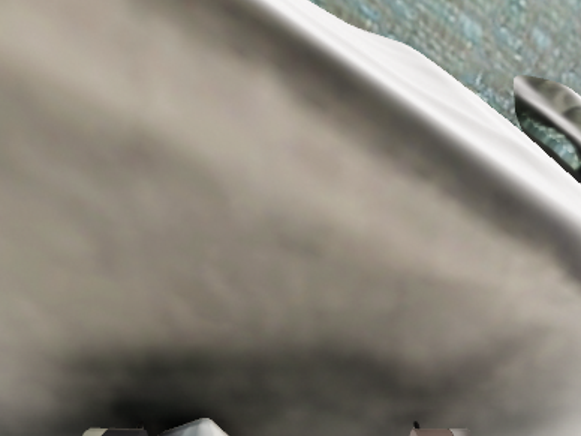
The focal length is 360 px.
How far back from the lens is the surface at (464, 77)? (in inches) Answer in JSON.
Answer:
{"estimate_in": 23.2}
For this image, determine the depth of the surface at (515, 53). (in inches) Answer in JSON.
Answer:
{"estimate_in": 22.5}
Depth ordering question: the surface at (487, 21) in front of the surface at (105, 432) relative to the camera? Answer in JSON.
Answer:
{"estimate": false}
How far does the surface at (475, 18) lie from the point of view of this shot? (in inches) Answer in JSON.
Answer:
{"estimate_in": 21.6}
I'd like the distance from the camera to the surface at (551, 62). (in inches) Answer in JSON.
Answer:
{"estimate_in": 22.8}
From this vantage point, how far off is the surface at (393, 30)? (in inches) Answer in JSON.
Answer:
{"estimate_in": 21.9}
